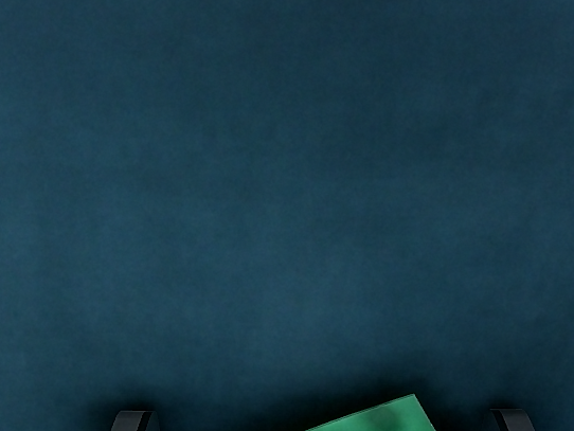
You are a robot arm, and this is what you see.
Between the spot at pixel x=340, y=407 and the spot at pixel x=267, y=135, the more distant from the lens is the spot at pixel x=340, y=407.
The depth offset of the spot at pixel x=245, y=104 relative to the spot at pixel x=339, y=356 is -0.02 m.
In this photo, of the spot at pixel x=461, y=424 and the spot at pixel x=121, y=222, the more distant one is the spot at pixel x=461, y=424.
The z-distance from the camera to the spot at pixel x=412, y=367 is 0.11 m.
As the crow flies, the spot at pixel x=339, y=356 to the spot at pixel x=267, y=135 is 0.05 m.
